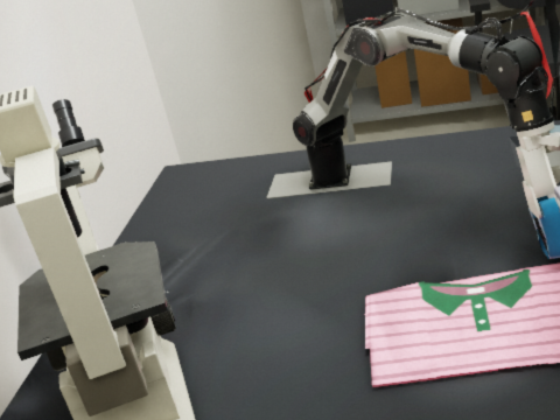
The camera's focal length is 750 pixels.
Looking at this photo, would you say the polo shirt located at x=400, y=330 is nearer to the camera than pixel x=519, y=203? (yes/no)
yes
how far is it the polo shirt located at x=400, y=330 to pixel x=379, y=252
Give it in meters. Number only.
0.234
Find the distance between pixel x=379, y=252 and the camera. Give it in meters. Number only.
1.251
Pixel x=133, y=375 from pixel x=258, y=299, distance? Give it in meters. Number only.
0.358
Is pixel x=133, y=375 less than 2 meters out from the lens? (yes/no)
yes
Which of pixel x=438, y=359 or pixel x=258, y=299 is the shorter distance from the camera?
pixel x=438, y=359
